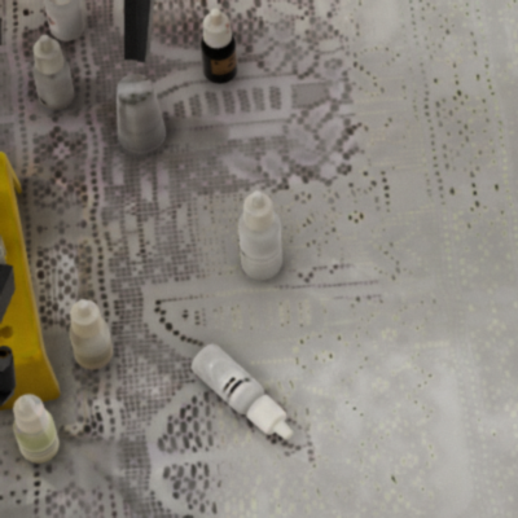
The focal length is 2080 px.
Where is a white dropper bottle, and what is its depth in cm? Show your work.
Location: (268, 254)
Edge pixels: (239, 247), (280, 244)
Size in pixels = √((280 − 239)² + (247 − 244)²) = 41 px
Real size ≈ 2.6 cm
Distance from the camera = focal length × real size ÷ size in pixels = 2080 × 2.6 ÷ 41 = 131.9 cm
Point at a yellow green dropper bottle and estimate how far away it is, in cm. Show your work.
Location: (44, 451)
Edge pixels: (18, 444), (56, 433)
Size in pixels = √((56 − 18)² + (444 − 433)²) = 40 px
Real size ≈ 2.4 cm
Distance from the camera = focal length × real size ÷ size in pixels = 2080 × 2.4 ÷ 40 = 124.8 cm
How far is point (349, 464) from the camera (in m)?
1.261
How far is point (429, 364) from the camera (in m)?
1.296
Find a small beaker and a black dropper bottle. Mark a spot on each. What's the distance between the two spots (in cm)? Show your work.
Small beaker: at (144, 119), depth ≈ 133.3 cm
Black dropper bottle: at (227, 65), depth ≈ 137.3 cm
Offset in the image plane ≈ 6.3 cm
Depth offset = 137.3 − 133.3 = 4.0 cm
Total distance = √(offset in the image plane² + depth offset²) = √(6.3² + 4.0²) = 7.5 cm
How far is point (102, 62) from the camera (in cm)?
139.7
